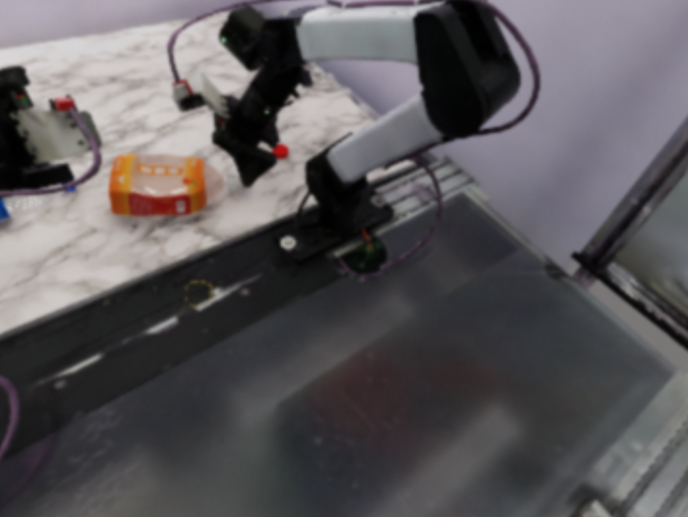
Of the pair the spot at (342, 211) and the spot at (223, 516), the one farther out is the spot at (342, 211).
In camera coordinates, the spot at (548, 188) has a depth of 77.1cm.
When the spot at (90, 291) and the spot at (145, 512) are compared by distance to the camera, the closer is the spot at (145, 512).
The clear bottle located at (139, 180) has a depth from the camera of 69.5cm.
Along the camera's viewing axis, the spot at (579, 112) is 66.4cm out.
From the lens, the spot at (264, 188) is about 80.7cm away.
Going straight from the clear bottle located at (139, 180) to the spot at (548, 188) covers 65.8cm.
